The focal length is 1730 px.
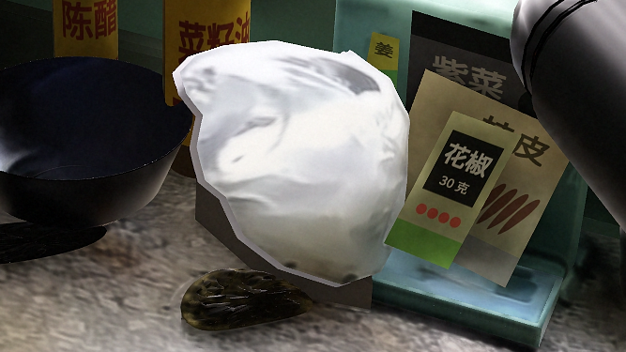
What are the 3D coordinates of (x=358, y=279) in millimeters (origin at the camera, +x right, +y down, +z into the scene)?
(38, 85, 1430)

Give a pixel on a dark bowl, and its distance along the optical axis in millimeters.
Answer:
[55,153], 1612 millimeters

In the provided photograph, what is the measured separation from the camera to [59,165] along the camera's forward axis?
1609 millimetres

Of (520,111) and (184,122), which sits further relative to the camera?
(184,122)

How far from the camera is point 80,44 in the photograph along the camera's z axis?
1611 mm

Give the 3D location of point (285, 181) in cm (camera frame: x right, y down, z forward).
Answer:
(-2.2, 0.5, 138.8)

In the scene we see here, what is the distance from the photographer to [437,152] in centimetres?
139.2

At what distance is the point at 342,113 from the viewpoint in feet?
4.40

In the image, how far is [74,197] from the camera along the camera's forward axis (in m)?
1.46

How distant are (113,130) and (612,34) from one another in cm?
89.0

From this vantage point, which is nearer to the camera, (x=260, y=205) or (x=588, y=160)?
(x=588, y=160)

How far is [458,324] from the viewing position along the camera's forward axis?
1.44m

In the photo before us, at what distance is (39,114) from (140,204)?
0.538 ft

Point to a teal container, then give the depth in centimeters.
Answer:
(416,222), 141.8 centimeters

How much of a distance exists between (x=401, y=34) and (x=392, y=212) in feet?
0.48

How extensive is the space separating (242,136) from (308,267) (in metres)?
0.13

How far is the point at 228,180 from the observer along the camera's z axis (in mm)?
1398

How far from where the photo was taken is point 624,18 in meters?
0.80

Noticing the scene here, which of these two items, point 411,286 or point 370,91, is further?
point 411,286
